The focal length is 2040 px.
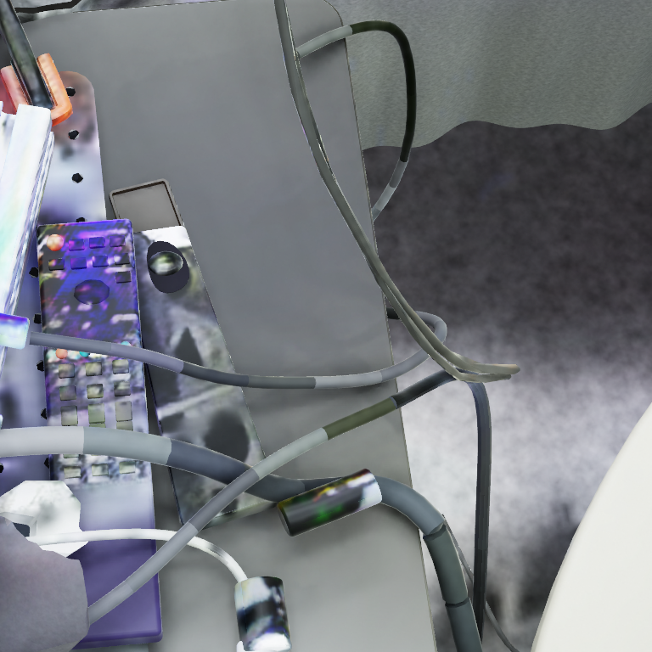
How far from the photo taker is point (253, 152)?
1.074 m

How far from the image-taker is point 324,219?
3.479ft

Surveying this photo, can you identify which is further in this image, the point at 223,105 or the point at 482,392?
the point at 223,105

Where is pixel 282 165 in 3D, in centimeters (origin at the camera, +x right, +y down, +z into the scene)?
(-2.3, -8.4, 107.1)

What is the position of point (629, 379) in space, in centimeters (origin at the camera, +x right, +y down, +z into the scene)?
(27.1, 4.8, 181.8)

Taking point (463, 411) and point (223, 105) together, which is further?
point (463, 411)

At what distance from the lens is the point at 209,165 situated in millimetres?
1069

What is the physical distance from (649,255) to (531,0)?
0.697 meters

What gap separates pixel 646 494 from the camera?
40.75 inches

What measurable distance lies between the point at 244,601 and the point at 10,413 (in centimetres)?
15.0

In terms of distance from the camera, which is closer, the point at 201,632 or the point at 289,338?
the point at 201,632

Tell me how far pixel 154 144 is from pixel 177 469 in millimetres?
187

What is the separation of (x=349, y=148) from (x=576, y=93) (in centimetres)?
29.7

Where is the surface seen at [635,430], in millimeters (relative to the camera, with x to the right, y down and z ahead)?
(160, 54, 1050)

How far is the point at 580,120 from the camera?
1360mm

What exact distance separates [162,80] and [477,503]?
0.922 ft

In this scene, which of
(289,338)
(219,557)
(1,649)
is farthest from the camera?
(289,338)

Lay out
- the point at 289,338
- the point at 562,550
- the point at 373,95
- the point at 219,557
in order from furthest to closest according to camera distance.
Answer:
the point at 562,550, the point at 373,95, the point at 289,338, the point at 219,557

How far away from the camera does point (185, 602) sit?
976mm

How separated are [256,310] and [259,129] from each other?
10.5 centimetres

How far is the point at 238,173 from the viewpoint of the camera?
106.8 centimetres

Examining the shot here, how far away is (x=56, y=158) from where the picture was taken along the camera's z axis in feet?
3.450

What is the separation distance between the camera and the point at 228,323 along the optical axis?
1.035 metres
